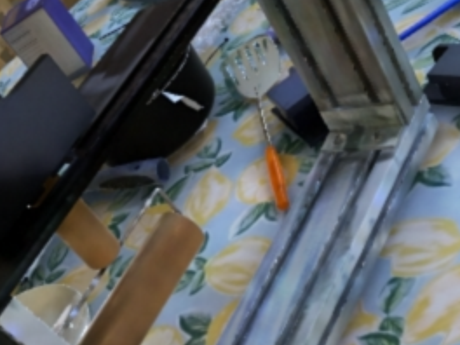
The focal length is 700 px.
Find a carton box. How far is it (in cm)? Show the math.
Pixel: (35, 33)
Edges: (20, 3), (76, 79)
Span in the image = √((76 - 20)² + (79 - 3)²) = 94 px
Real span ≈ 16.2 cm
Distance from the camera = focal length × real span / span in the image = 700 × 16.2 / 94 = 120.6 cm
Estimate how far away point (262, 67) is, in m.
0.875
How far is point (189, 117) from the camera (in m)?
0.853
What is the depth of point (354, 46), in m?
0.567
